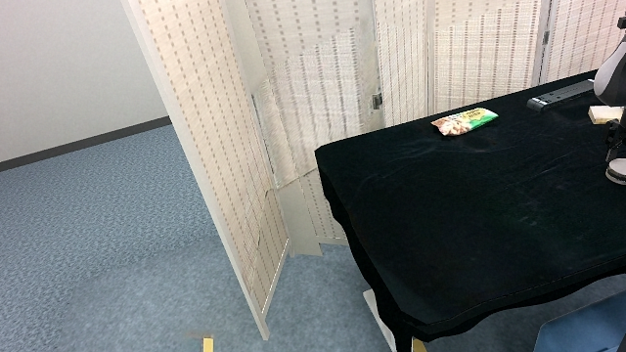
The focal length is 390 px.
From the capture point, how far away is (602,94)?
760 millimetres

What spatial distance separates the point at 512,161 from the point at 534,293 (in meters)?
0.431

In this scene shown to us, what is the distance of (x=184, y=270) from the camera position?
1943 millimetres

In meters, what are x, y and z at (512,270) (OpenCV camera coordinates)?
(0.407, 0.193, 0.796)

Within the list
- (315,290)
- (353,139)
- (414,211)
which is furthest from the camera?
(315,290)

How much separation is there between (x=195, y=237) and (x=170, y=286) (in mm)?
336

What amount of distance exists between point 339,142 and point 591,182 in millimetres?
711

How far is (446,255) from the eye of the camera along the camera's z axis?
855 mm

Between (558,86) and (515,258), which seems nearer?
(515,258)

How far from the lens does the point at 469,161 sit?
3.660ft

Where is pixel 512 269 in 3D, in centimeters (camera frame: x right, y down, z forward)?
(40.8, 19.1, 79.8)

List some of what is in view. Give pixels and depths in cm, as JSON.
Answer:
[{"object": "long grey bar", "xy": [567, 96], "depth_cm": 127.8}]

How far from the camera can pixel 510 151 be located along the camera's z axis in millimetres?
1125

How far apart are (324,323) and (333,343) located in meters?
0.098

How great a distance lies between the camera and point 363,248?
36.34 inches

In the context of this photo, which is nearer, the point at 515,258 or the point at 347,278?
the point at 515,258

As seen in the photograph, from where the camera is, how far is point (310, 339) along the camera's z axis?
151.9 cm

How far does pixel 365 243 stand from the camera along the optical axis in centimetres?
92.4
